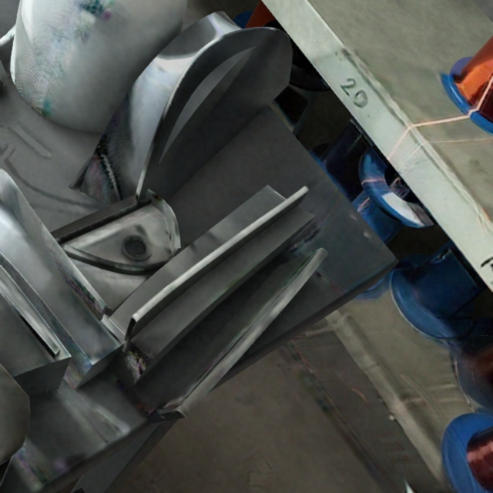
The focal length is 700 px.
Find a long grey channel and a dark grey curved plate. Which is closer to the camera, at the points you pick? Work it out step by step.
Long grey channel: at (216, 275), depth ≈ 37.8 cm
Dark grey curved plate: at (206, 115), depth ≈ 43.9 cm
Compare the depths: 37.8 < 43.9
Closer: long grey channel
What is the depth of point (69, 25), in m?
0.394
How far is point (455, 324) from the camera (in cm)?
166.1
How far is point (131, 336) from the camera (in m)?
0.338
